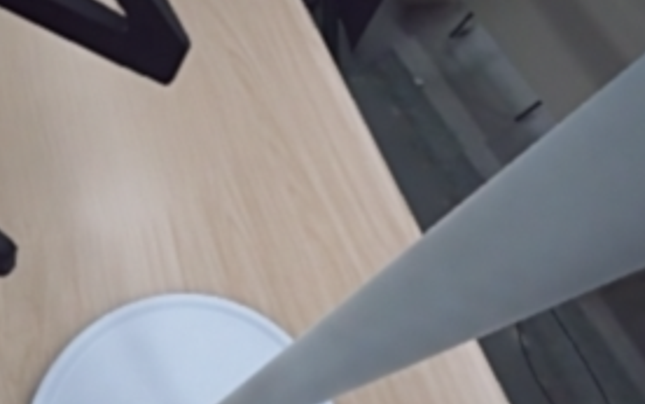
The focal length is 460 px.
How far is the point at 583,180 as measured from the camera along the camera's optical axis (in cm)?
5.8

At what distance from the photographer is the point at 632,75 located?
0.057 m

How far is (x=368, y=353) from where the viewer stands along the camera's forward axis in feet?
0.307

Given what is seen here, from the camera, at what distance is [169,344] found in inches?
11.82

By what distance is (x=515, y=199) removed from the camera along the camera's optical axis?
0.065 meters

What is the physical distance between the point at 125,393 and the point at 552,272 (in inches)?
11.27

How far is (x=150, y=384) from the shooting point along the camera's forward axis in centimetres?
28.0

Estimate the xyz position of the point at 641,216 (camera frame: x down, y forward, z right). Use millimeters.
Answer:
(3, 56, 30)

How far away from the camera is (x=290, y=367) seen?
0.392 feet

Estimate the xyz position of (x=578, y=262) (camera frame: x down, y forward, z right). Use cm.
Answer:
(0.8, 6.2, 2.8)

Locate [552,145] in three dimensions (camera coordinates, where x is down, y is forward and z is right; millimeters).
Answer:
(-5, 63, 24)

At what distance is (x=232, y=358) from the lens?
31.5 cm

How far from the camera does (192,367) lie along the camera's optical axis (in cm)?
29.8
